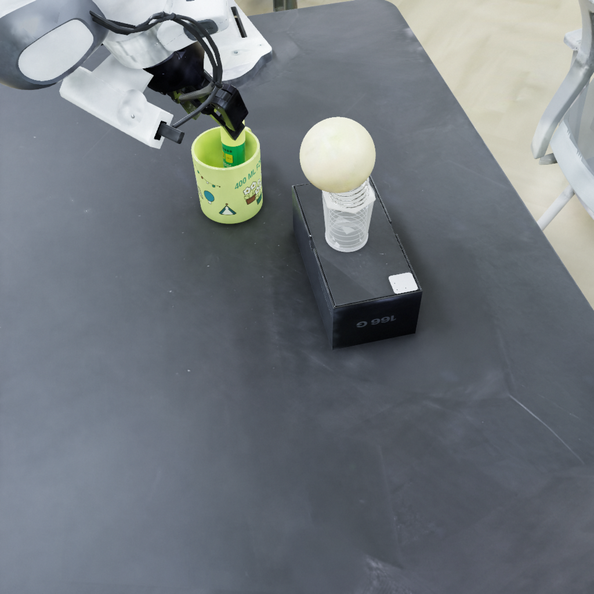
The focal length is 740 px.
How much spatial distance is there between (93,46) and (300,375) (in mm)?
397

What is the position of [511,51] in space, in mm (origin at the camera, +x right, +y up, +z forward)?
(729, 832, 2518)

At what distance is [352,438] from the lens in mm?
774

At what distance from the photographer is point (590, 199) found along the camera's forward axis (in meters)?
1.36

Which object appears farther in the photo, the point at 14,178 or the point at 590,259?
the point at 590,259

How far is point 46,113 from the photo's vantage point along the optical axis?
113.8cm

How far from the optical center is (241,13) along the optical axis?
1279mm

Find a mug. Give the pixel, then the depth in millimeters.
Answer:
(243, 181), 929 millimeters

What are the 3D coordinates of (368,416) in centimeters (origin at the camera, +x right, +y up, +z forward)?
(7.6, -12.7, 79.1)

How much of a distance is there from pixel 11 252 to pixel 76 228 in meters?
0.09

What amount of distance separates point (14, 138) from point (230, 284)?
0.45m

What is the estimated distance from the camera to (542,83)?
7.876 feet

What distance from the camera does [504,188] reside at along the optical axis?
39.86 inches

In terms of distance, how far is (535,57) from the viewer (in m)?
2.50

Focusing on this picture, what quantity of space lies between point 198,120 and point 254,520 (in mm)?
636

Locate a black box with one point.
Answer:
(347, 325)

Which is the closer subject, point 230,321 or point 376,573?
point 376,573

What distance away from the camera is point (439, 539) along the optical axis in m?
0.70

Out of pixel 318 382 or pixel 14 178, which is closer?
pixel 318 382

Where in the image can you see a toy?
(347, 152)
